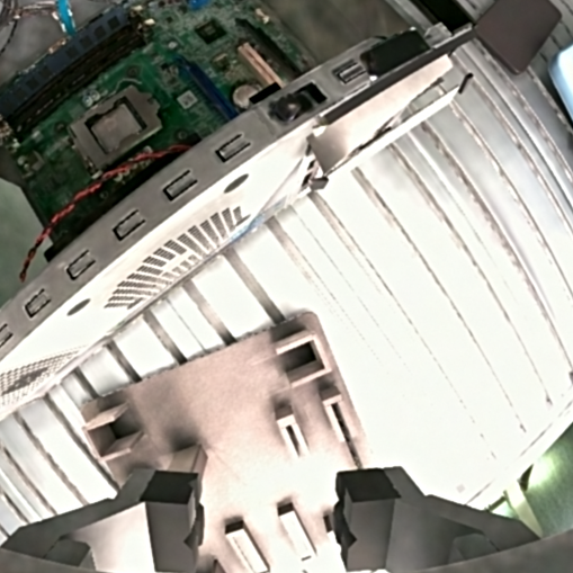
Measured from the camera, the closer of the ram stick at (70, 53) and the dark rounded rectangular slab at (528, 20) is the ram stick.
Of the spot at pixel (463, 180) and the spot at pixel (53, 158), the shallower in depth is the spot at pixel (53, 158).
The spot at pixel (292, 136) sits 0.143 m from the camera.
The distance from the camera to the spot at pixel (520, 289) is 0.325 m.
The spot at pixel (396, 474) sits 0.076 m from the camera.
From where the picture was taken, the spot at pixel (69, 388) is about 0.294 m away.
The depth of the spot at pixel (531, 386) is 0.327 m.
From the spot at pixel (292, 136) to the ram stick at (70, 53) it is 0.249 m.
